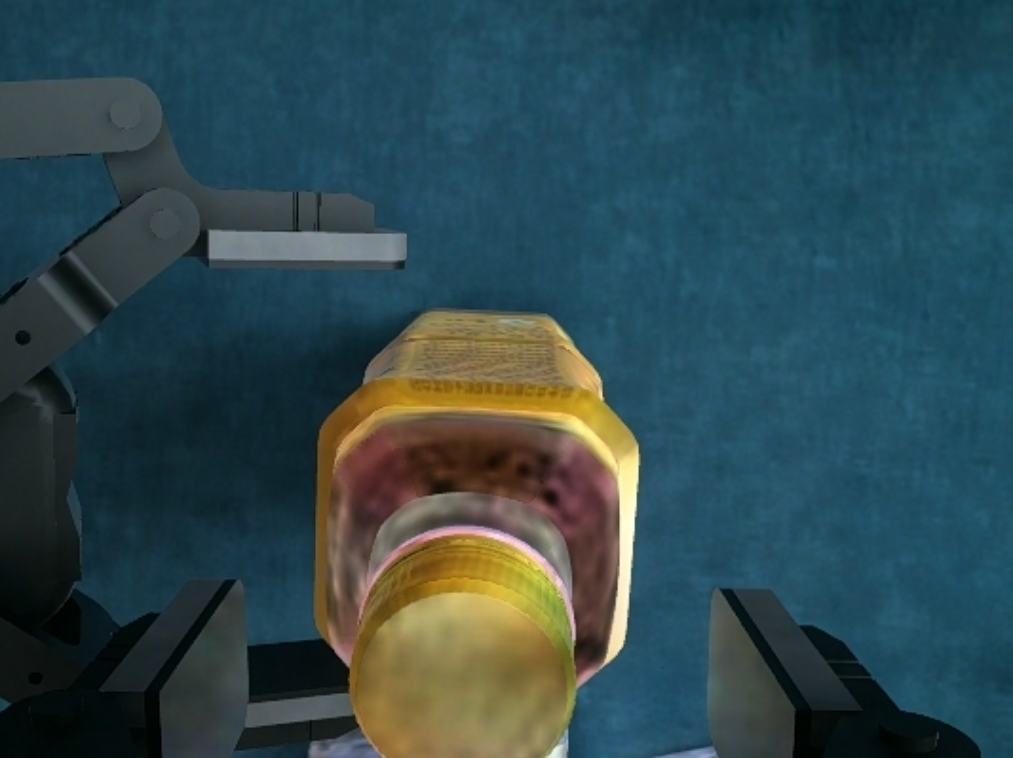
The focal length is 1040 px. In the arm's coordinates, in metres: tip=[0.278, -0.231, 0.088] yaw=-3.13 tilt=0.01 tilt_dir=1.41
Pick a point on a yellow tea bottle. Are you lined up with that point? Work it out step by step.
Yellow tea bottle: pixel (453, 386)
Spot straight below the gripper: (476, 572)
Error right in the picture ≈ -0.005 m
Error up in the picture ≈ 0.027 m
Picture right, in the arm's axes = (cos(yaw), sin(yaw)) = (cos(-3.13), sin(-3.13)) = (-1.000, -0.012)
Picture up, in the arm's axes = (-sin(yaw), cos(yaw)) = (0.012, -1.000)
Move = error right × picture right + error up × picture up = -0.005 × (-1.000, -0.012) + 0.027 × (0.012, -1.000) = (0.005, -0.027) m
Goal = tip + move = (0.278, -0.231) + (0.005, -0.027) = (0.283, -0.258) m
Length of the move = √(0.005² + (-0.027)²) = 0.027 m
Lined up (within 0.02 m)? 0.027 ≥ 0.02, so no
